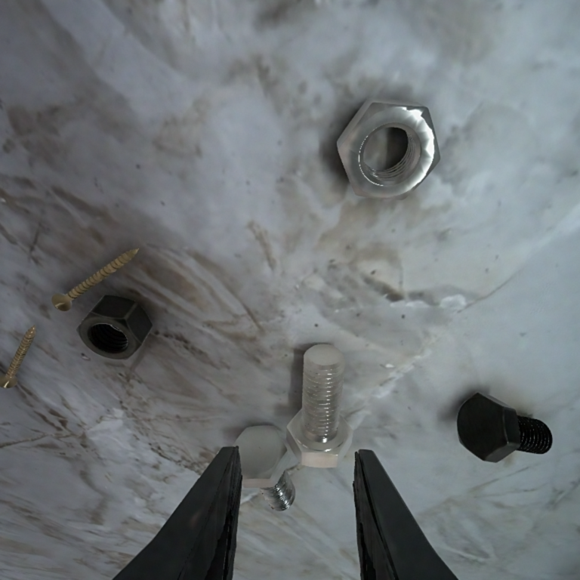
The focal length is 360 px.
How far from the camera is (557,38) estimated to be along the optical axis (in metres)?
0.08

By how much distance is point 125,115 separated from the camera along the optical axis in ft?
0.32

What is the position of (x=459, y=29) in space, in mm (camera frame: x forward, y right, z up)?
(82, 39, 59)

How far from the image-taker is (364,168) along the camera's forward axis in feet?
0.29

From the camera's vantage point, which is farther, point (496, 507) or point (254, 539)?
point (254, 539)

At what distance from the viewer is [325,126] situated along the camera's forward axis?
0.10 m

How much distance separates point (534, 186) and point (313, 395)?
3.76 inches

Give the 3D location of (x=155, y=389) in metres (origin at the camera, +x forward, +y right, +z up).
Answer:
(0.160, -0.060, -0.044)

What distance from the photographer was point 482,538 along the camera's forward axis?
0.710 feet

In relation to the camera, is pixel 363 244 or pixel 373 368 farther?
pixel 373 368

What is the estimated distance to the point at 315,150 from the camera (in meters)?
0.10

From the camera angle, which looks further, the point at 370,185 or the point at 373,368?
the point at 373,368

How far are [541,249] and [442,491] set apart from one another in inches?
5.66

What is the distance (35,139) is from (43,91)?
0.01 meters

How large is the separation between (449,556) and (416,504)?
73mm

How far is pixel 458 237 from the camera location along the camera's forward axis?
110 millimetres

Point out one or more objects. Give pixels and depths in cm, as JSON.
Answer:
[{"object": "black screw", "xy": [507, 431], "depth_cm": 12.9}, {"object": "silver nut", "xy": [390, 112], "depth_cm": 8.1}, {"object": "black nut", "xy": [95, 337], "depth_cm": 13.0}, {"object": "silver screw", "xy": [270, 467], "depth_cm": 15.1}, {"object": "thin brass screw", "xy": [60, 301], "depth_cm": 12.8}]

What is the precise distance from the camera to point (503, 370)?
139mm
